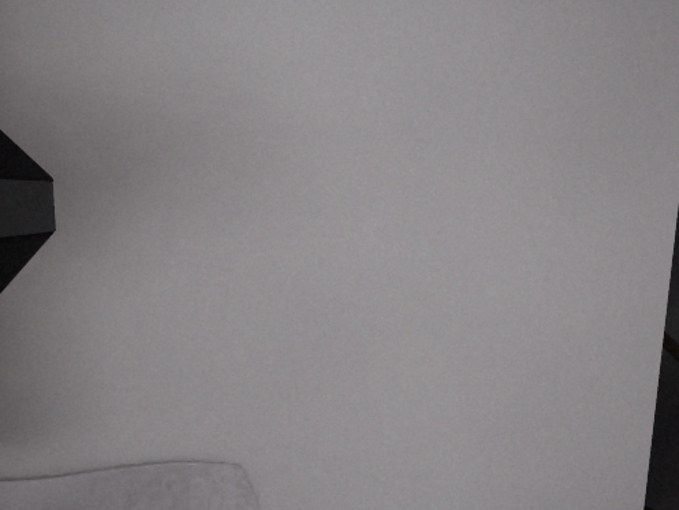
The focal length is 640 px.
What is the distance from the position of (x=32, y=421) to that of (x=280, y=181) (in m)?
0.186

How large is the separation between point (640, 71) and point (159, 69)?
0.905 feet

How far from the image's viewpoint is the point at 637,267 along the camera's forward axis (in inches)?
16.52

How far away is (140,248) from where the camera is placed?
331 millimetres

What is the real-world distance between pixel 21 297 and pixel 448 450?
0.276 metres

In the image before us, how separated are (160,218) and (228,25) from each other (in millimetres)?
103

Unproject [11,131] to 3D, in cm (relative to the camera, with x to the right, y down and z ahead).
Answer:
(-15.5, -5.8, 30.0)

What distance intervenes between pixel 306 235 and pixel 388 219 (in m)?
0.048

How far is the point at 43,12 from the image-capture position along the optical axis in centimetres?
29.0

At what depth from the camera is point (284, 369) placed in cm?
37.3

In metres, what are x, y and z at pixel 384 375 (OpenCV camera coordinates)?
(0.028, 0.074, 0.392)

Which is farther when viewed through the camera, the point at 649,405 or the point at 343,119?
the point at 649,405

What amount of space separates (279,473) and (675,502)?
5.354ft

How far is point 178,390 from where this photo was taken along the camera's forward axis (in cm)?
36.0

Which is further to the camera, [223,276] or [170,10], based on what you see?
[223,276]

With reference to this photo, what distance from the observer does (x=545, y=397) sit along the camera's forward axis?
1.413ft

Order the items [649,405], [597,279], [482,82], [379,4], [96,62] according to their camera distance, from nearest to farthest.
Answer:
[96,62], [379,4], [482,82], [597,279], [649,405]

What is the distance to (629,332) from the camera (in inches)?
17.08

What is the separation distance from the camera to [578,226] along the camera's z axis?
398 mm

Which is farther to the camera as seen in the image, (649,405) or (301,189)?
(649,405)

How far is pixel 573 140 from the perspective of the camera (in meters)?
0.380

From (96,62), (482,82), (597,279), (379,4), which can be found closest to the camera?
(96,62)

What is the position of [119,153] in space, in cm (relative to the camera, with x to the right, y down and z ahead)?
(-10.9, -5.0, 31.5)
